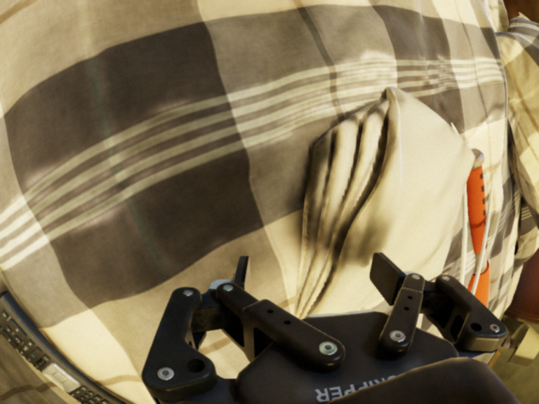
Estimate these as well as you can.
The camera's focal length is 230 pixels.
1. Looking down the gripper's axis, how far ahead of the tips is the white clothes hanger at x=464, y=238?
Around 4.8 centimeters forward.
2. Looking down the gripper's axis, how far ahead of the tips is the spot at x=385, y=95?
Around 3.5 centimeters forward.
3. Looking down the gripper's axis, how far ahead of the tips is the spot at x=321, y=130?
Around 1.2 centimeters forward.
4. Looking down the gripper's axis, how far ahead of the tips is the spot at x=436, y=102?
Around 7.3 centimeters forward.
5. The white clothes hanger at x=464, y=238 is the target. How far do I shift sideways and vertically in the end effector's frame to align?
Move the gripper 21.3 centimeters to the right and 1.5 centimeters down.
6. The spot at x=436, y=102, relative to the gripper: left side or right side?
Right, that's it.
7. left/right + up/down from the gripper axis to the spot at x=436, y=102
The in-plane displacement from the gripper axis to the spot at x=436, y=102 amounts to 16.5 centimeters to the right and 14.5 centimeters up.
